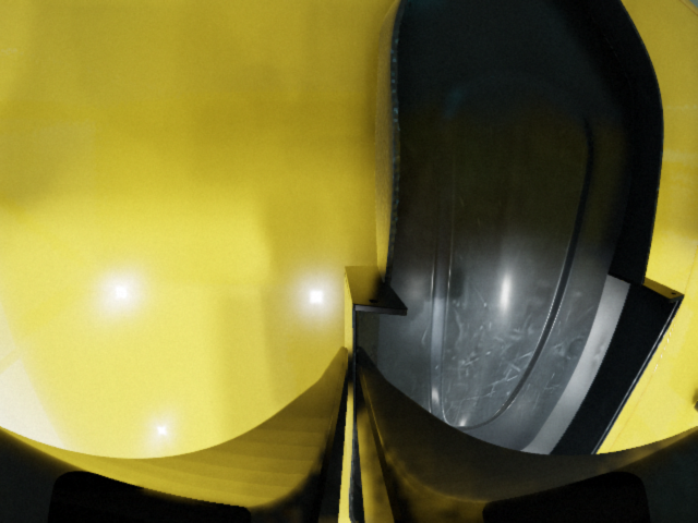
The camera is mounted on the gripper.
the spot at (411, 107) range from camera - 11.2 centimetres
the spot at (408, 372) camera distance - 14.8 centimetres
line length the spot at (408, 372) to the spot at (613, 406) - 11.4 centimetres
the spot at (58, 153) observed depth - 12.4 centimetres
Euclidean distance the spot at (58, 153) to the spot at (43, 82) - 4.5 centimetres
